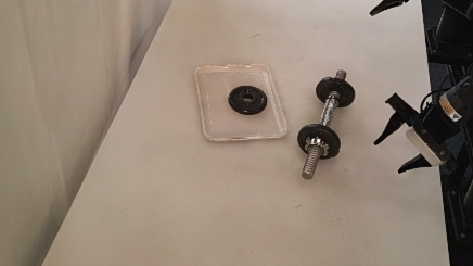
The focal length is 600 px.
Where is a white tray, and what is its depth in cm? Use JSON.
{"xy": [215, 95], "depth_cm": 146.0}
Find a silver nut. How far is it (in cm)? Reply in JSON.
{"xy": [323, 150], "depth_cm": 126.6}
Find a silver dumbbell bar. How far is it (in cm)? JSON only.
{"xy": [329, 114], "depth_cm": 134.6}
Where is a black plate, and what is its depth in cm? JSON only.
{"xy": [326, 133], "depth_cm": 126.0}
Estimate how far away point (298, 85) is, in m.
1.51
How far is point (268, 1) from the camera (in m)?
1.80
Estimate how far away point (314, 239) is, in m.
1.16
